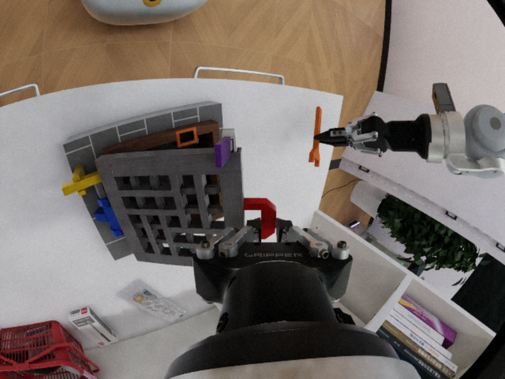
<question>Robot, how far forward along the approach axis is the small white box at x=79, y=316 from your fingertips?</question>
<answer>~0.7 cm</answer>
<question>How far forward along the tool axis does the clear packet at x=138, y=293 sit relative to the gripper's fingertips?</question>
<answer>~10.0 cm</answer>
<question>For alignment with the small white box at x=79, y=316, what lateral step should the arm take?</question>
<answer>left: 36.4 cm</answer>
<question>On which side, left or right, of the fingers is the clear packet at x=138, y=293?</question>
<answer>left</answer>
